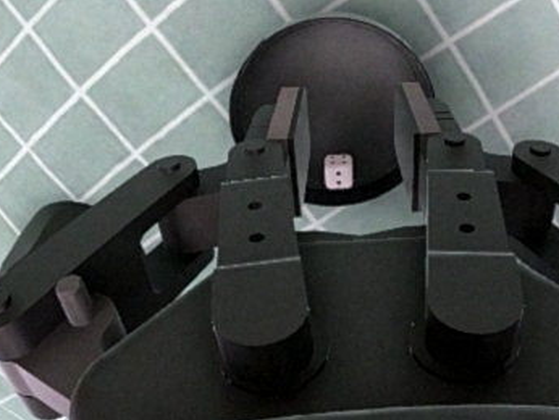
### Compare the surface at (105, 230) with the surface at (220, 84): which one is closer to the camera?
surface at (105, 230)

### Compare the surface at (54, 348) with the surface at (302, 36): which one is closer to the camera?
surface at (54, 348)

### Compare the surface at (133, 259) with the surface at (550, 314): which one is closer to the camera?
surface at (550, 314)

### Need depth of the surface at (354, 246) from the camera. I need it in millimeters. Leave out the unit.
86

### How far would I have to move to get from the surface at (550, 314) to the surface at (54, 348) in a straight line in millimeters? Leave out the unit.
77

### Please estimate how far the surface at (220, 84) lies from the surface at (302, 36). I need it in millimeters. Leave out the unit.
42

